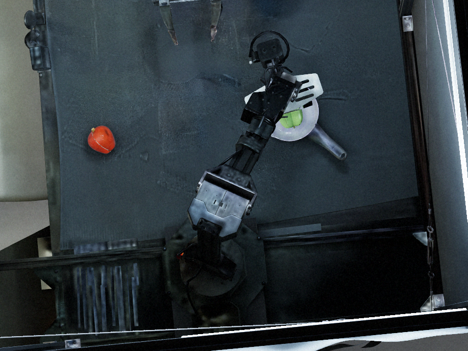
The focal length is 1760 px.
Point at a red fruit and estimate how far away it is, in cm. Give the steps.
Position in the image: (105, 141)
Opposite edges: (95, 127), (114, 146)
Apparent size = √((114 - 95)² + (146 - 127)²) = 27 px
Physical size ≈ 5.4 cm
Distance = focal length × physical size / apparent size = 1760 × 5.4 / 27 = 352.0 cm
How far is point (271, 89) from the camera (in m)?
3.278
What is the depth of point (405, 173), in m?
3.526
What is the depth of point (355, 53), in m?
3.563
